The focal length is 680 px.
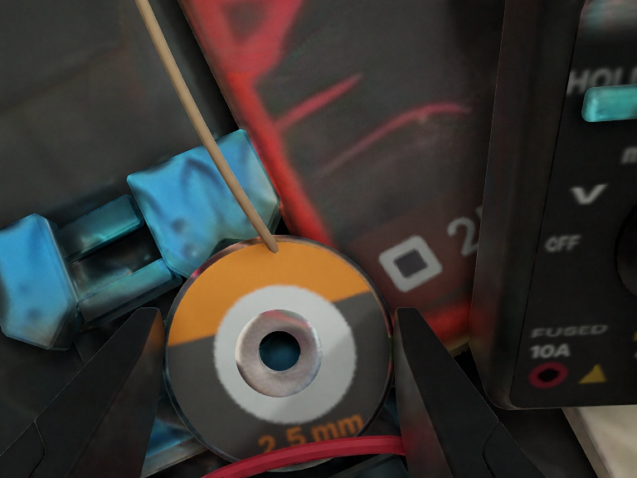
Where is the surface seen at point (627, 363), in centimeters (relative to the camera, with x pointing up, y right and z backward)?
(-2.4, 6.0, -13.1)

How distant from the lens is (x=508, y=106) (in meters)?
0.110

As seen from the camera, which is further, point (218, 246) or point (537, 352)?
point (218, 246)

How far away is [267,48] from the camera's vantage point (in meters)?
0.166

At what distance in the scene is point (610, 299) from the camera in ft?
0.394

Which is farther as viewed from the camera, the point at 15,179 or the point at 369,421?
the point at 15,179

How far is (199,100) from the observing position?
183mm

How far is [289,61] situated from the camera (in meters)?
0.166

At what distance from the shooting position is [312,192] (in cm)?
15.9

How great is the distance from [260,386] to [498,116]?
2.80 inches

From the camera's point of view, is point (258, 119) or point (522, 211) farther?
point (258, 119)

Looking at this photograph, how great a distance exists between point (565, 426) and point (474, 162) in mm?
69

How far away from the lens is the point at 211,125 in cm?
18.2

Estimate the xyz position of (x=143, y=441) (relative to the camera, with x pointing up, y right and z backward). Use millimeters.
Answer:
(-38, -33, -128)

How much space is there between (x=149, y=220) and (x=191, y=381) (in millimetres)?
40

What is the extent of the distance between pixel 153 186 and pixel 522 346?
0.291ft

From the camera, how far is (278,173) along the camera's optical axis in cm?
16.0
